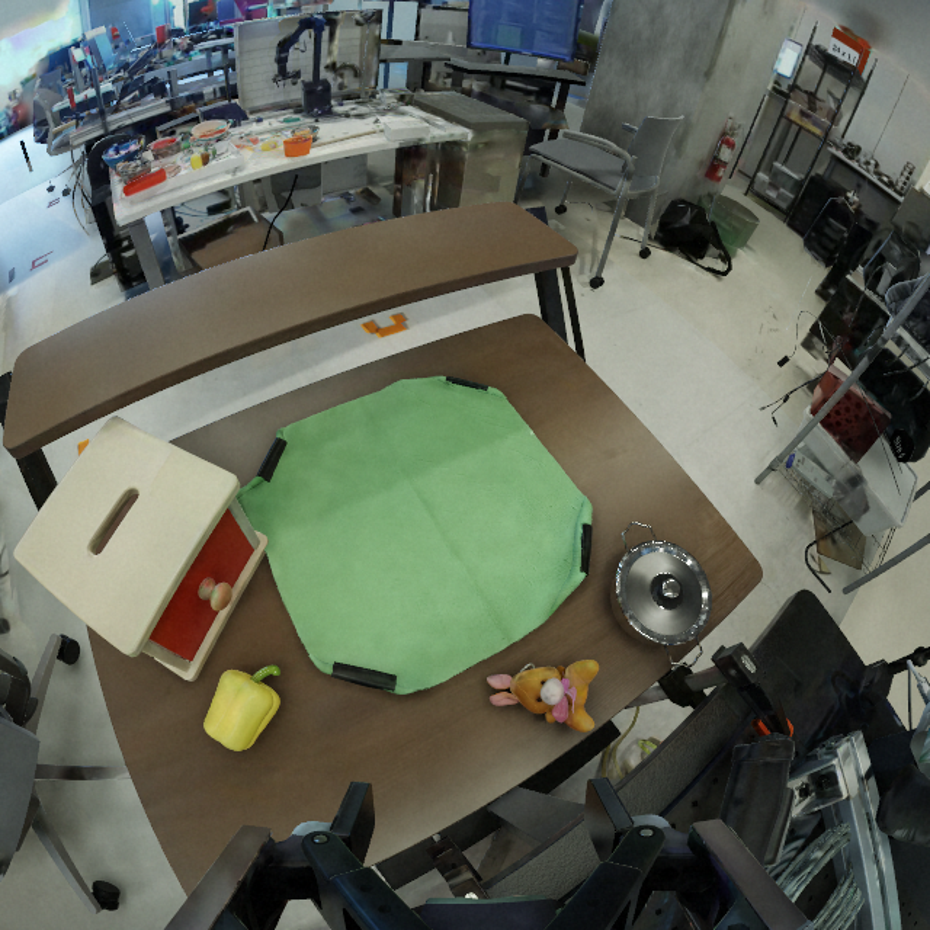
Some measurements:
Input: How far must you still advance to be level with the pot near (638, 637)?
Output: 8.9 inches
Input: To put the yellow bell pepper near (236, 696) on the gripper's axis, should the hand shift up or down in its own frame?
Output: Down
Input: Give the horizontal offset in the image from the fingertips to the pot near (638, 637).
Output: Right: 5.8 inches
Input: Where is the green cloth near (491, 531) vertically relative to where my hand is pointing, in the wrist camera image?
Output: Up: 4.1 inches
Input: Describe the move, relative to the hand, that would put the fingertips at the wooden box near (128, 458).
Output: Left: 10.5 inches; up: 6.0 inches; forward: 5.2 inches
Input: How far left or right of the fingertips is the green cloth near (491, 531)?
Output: Right: 0.8 inches
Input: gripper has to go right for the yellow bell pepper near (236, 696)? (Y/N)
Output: N
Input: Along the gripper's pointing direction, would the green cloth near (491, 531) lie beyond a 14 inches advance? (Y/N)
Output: N
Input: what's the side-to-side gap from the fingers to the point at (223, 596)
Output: Left: 7.2 inches
